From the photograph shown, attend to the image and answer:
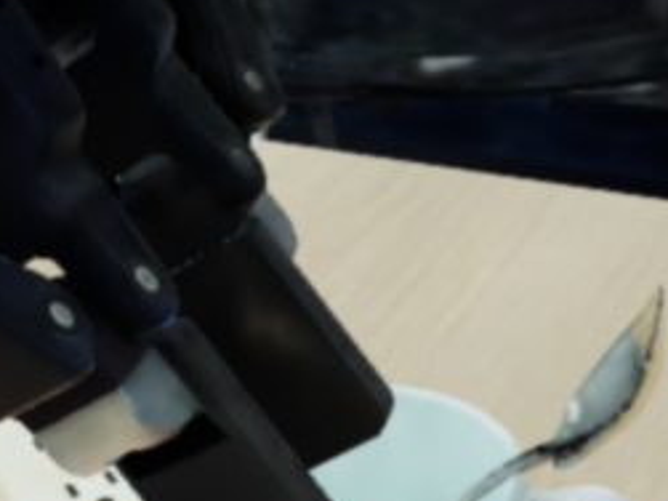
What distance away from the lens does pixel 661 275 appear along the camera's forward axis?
2.227ft

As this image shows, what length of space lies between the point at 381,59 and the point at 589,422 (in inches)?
46.16

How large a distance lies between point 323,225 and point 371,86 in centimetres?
84.7

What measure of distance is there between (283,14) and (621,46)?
0.954 feet

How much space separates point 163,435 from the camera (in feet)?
0.740

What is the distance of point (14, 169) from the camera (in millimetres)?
220

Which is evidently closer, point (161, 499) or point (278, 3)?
point (161, 499)

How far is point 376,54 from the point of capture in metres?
1.561

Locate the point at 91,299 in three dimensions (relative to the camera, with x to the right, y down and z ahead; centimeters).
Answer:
(-3.0, 0.6, 22.3)

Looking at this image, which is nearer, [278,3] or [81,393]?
[81,393]

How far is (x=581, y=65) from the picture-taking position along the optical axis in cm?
154.3

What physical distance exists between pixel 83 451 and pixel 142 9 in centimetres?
6.3

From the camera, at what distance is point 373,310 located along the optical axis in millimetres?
668

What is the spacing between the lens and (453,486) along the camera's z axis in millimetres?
462

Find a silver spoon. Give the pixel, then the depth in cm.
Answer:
(621, 382), 40.2 cm

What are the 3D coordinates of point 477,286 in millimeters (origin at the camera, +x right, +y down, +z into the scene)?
(54, 14, 680)

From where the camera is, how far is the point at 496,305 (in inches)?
26.25

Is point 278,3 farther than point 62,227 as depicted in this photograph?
Yes
